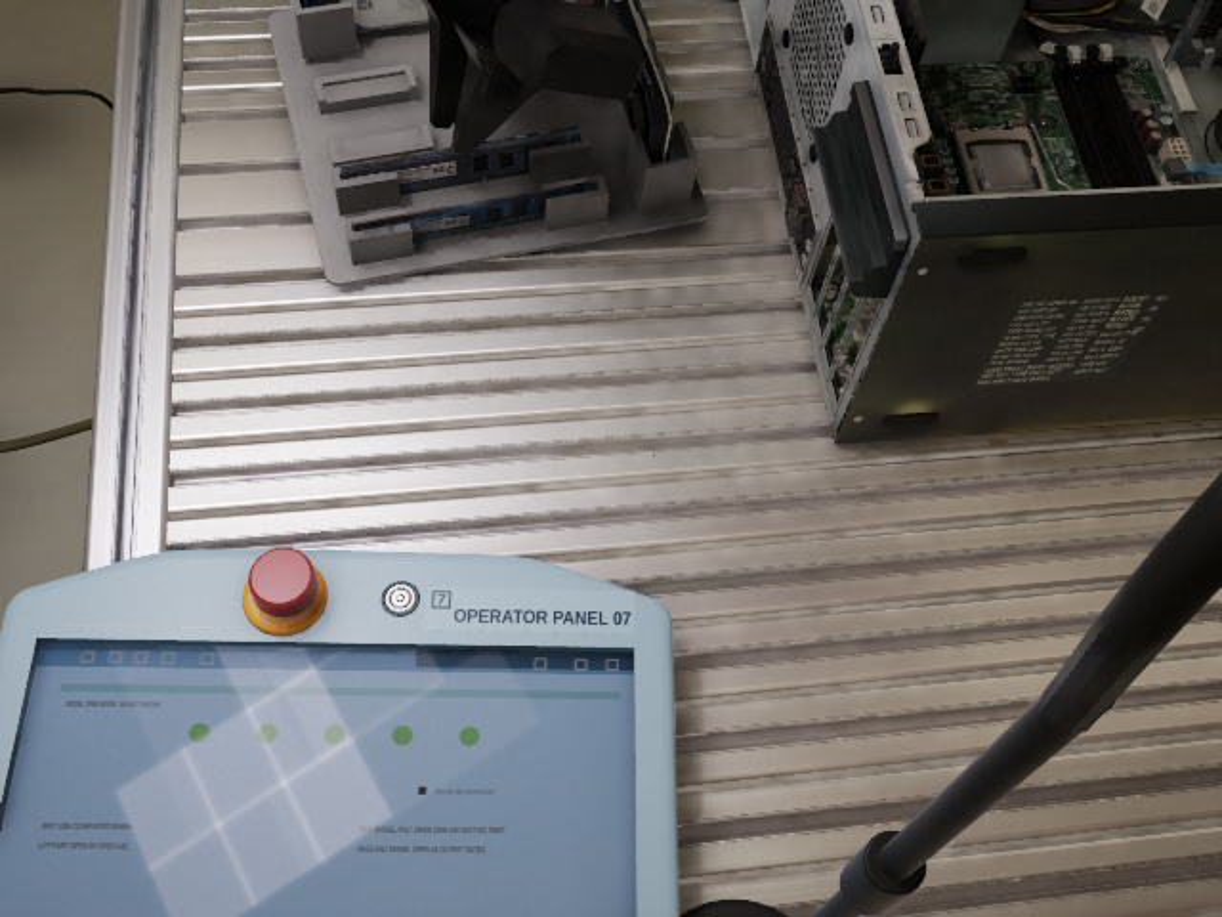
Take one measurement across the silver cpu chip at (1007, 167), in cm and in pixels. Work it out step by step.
Real size ≈ 3.4 cm
Edges: (973, 169), (1032, 166)
Size in the image = sqrt((1032 - 973)^2 + (169 - 166)^2) = 59 px
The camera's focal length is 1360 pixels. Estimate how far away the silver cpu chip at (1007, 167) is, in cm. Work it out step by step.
Depth = focal length * real size / size in the image = 1360 * 3.4 / 59 = 78.4 cm
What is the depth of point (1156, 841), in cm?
62.1
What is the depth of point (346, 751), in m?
0.59
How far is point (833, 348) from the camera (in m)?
0.72
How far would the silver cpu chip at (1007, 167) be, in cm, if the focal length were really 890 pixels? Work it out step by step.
Depth = focal length * real size / size in the image = 890 * 3.4 / 59 = 51.3 cm
